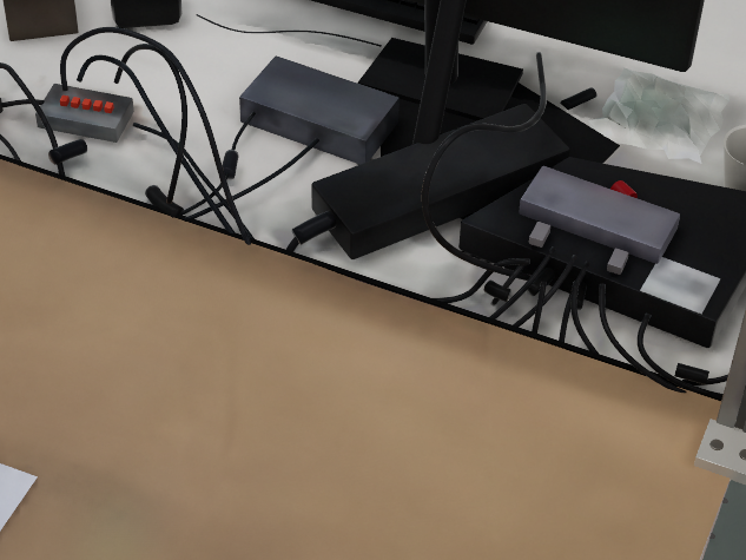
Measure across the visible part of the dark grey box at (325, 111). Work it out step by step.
Physical span ≈ 15.6 cm
Opposite edges: (249, 84), (388, 134)
Apparent span = √((388 - 249)² + (134 - 84)²) = 148 px
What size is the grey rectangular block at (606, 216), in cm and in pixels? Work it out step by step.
Physical span ≈ 14.6 cm
Opposite edges: (528, 188), (671, 240)
Apparent span = √((671 - 528)² + (240 - 188)²) = 152 px
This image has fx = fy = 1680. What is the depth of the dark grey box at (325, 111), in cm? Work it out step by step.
Depth = focal length · physical span / apparent span = 1680 · 15.6 / 148 = 177.1 cm
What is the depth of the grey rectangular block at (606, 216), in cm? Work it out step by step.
Depth = focal length · physical span / apparent span = 1680 · 14.6 / 152 = 161.4 cm
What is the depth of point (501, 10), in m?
1.72
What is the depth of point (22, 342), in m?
1.54
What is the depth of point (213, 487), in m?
1.43
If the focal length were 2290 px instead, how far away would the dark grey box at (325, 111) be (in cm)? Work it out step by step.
Depth = focal length · physical span / apparent span = 2290 · 15.6 / 148 = 241.4 cm
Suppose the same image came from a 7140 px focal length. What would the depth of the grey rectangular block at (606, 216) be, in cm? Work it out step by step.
Depth = focal length · physical span / apparent span = 7140 · 14.6 / 152 = 685.8 cm
